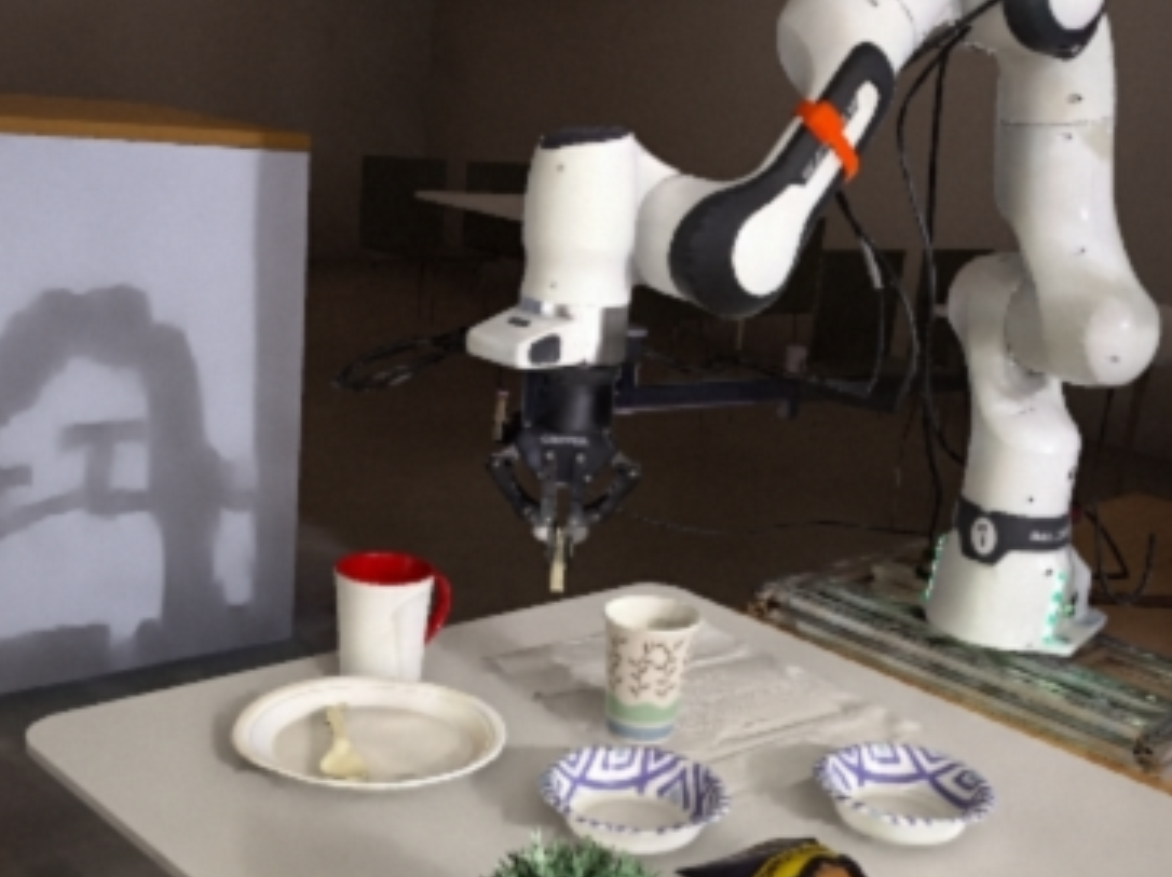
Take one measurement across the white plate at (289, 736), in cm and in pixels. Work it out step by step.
Real span ≈ 22.2 cm
Edges: (230, 734), (504, 734)
Apparent span = 504 − 230 = 274 px
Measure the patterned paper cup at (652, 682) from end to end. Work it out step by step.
Real span ≈ 13.3 cm
Edges: (652, 595), (652, 743)
Apparent span = 743 − 595 = 148 px
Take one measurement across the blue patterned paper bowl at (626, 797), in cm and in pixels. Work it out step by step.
Real span ≈ 14.2 cm
Edges: (547, 800), (730, 800)
Apparent span = 730 − 547 = 183 px
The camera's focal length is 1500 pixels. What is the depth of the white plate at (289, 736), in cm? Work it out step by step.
Depth = focal length × real span / apparent span = 1500 × 22.2 / 274 = 121.5 cm
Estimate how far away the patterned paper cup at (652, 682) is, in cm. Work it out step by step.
Depth = focal length × real span / apparent span = 1500 × 13.3 / 148 = 134.8 cm
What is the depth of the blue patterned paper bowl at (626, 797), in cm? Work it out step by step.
Depth = focal length × real span / apparent span = 1500 × 14.2 / 183 = 116.4 cm
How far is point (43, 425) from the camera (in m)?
2.847
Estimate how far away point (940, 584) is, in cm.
159.8
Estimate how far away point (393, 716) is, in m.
1.321
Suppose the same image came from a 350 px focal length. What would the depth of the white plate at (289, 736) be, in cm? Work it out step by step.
Depth = focal length × real span / apparent span = 350 × 22.2 / 274 = 28.4 cm
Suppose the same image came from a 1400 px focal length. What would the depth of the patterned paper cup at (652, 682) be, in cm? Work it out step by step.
Depth = focal length × real span / apparent span = 1400 × 13.3 / 148 = 125.8 cm
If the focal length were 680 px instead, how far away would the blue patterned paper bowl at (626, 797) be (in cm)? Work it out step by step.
Depth = focal length × real span / apparent span = 680 × 14.2 / 183 = 52.8 cm
